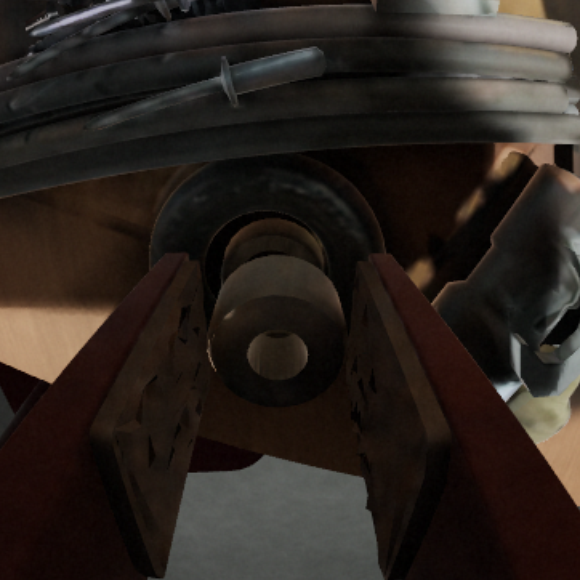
how wide the hollow cylinder @ (290, 306) is (cm)? Round it.
Around 2 cm, I'd say.
